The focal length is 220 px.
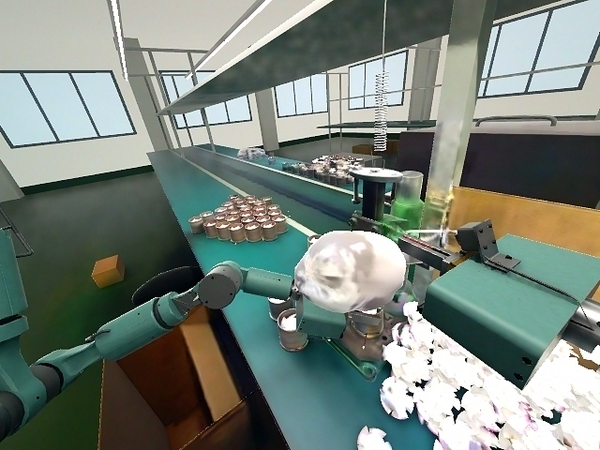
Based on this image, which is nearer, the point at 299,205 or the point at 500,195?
the point at 500,195

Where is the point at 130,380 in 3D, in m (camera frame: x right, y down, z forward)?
(-0.627, 0.574, 0.829)

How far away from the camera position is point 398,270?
18.7 cm

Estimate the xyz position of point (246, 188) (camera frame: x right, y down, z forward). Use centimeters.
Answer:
(-37.6, -25.2, 156.2)

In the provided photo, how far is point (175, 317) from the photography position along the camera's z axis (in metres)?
0.346

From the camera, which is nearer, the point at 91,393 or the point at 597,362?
the point at 597,362

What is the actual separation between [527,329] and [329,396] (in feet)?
1.138

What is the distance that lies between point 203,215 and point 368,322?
0.898 metres

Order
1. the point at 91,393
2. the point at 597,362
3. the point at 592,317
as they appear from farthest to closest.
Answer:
1. the point at 91,393
2. the point at 597,362
3. the point at 592,317

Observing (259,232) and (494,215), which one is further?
(259,232)

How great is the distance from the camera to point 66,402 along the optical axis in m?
1.128

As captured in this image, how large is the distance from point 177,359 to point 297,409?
77.9 cm

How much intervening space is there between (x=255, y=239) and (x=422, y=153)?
28.86 inches

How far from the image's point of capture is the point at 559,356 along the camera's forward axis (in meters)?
0.327

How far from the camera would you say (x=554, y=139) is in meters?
0.572

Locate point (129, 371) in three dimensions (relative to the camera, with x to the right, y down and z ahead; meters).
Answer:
(-0.621, 0.536, 0.817)

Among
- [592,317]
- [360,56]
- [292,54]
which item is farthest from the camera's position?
[360,56]

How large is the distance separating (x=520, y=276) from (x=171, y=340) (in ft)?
3.472

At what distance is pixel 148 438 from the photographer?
2.546 feet

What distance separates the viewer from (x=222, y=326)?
0.796 m

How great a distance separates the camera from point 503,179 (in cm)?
68.4

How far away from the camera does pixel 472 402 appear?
33.2cm

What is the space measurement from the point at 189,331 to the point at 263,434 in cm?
41.5
